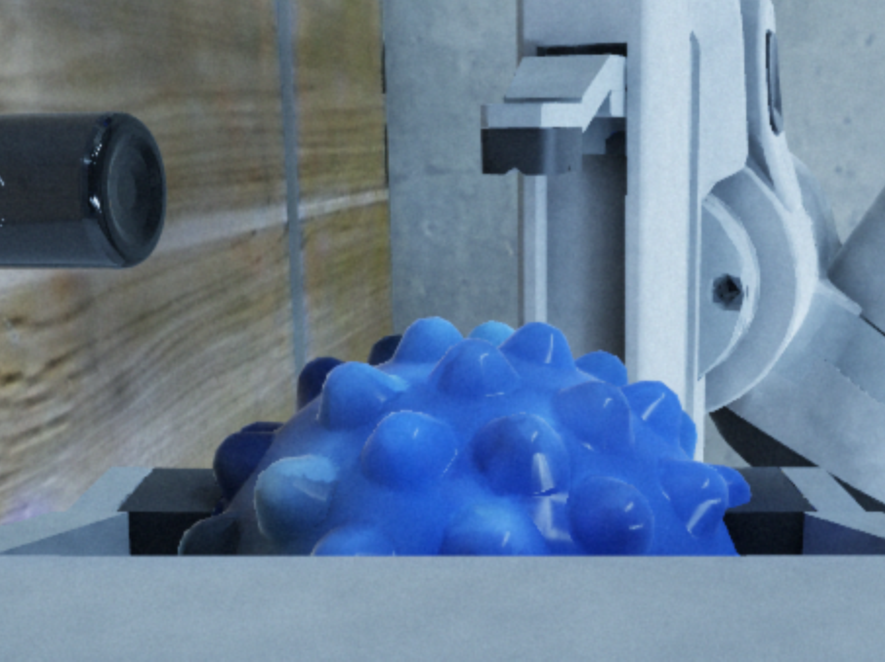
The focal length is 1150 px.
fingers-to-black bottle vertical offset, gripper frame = 1.7 centimeters up
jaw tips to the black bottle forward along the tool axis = 18.9 centimeters
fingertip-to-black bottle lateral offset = 11.6 centimeters to the left
